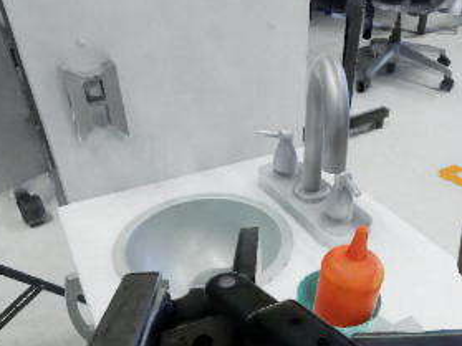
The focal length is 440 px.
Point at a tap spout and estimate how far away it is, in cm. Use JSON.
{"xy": [320, 98], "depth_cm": 39.3}
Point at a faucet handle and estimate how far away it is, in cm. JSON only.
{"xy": [288, 159], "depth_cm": 47.4}
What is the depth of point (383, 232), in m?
0.44
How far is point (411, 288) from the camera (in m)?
0.37
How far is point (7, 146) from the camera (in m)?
0.61
